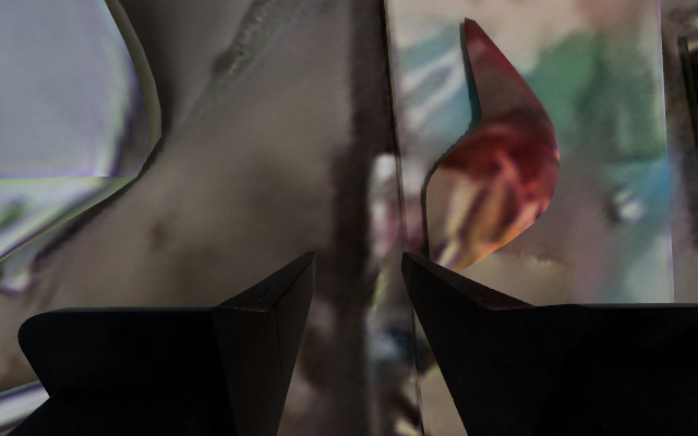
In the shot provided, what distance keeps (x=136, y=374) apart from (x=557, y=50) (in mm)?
307

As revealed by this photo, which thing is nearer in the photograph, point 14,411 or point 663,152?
point 14,411

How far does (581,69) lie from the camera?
0.587 feet

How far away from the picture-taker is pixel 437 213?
15.3 cm

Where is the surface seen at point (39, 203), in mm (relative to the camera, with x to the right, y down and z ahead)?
(-201, -10, 135)

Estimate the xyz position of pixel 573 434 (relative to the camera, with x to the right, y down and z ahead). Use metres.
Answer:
(0.042, 0.040, 0.038)

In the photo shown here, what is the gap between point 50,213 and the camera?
0.133 metres

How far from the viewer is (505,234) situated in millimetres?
141

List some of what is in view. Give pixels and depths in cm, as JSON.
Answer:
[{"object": "red leaf-shaped scrap", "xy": [520, 130], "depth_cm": 14.6}]

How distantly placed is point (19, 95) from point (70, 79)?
0.083 feet

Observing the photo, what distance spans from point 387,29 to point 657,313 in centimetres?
21.5

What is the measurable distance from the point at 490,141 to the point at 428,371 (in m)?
0.177

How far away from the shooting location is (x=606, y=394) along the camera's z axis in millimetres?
34

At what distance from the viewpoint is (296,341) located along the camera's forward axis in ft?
0.240

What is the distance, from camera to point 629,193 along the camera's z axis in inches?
7.14

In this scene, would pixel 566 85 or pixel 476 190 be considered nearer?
pixel 476 190

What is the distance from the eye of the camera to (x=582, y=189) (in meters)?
0.177

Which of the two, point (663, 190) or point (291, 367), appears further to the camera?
point (663, 190)
